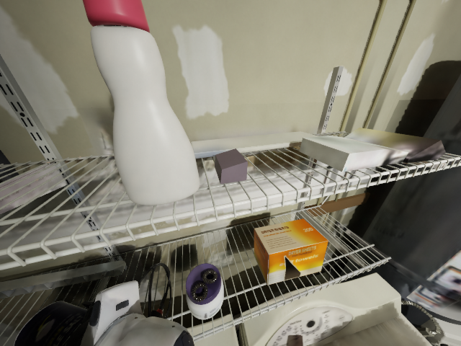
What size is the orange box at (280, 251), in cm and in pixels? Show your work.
Real span ≈ 22.6 cm
Edges: (255, 258), (327, 240)
Span in the image = √((327 - 255)² + (258 - 240)²) = 74 px
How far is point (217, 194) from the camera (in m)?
0.576
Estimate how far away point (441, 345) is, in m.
0.605
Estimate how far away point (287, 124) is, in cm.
52.7
